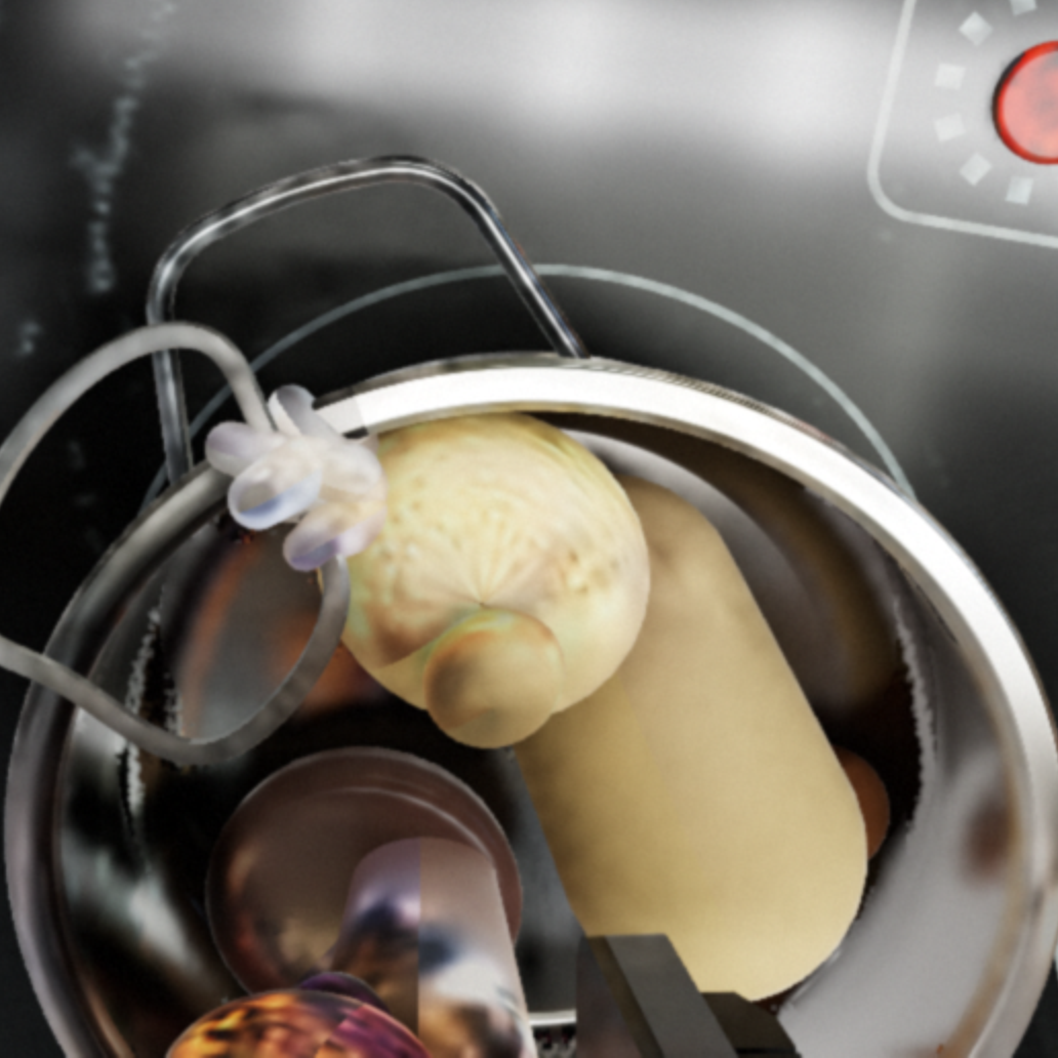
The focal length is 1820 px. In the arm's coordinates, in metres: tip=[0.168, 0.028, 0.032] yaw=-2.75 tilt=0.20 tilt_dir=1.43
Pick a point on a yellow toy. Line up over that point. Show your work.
Yellow toy: pixel (626, 720)
Where the gripper would land: (278, 1049)
Error right in the image ~ 0.029 m
Error up in the image ~ 0.018 m
Image right, in the arm's axes = (cos(yaw), sin(yaw)) = (cos(-2.75), sin(-2.75)) = (-0.924, -0.382)
Image up, in the arm's axes = (-sin(yaw), cos(yaw)) = (0.382, -0.924)
Move = error right * image right + error up * image up = 0.029 * (-0.924, -0.382) + 0.018 * (0.382, -0.924) = (-0.020, -0.028) m
Target = tip + move = (0.168, 0.028) + (-0.020, -0.028) = (0.148, 0.000) m
Distance to move = sqrt((-0.020)**2 + (-0.028)**2) = 0.034 m
Lined up to begin with (within 0.02 m)? 0.034 >= 0.02, so no
